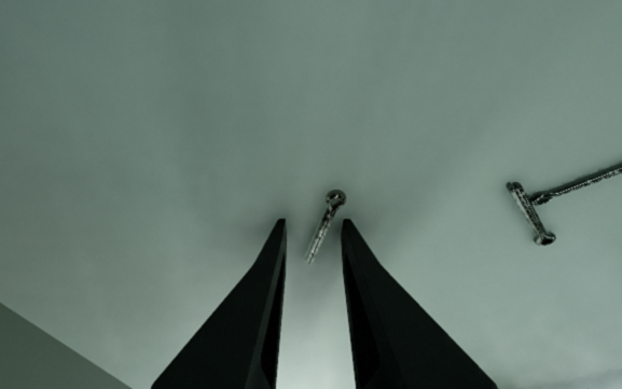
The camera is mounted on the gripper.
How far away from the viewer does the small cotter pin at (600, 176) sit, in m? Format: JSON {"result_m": 0.101}
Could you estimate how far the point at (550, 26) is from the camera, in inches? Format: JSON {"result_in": 2.7}
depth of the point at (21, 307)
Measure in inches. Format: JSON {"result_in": 7.4}
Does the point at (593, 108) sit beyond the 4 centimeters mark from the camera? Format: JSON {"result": true}
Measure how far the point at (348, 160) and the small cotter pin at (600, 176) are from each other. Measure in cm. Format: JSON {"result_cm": 9.5}
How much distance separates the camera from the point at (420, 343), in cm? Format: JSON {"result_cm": 6.3}
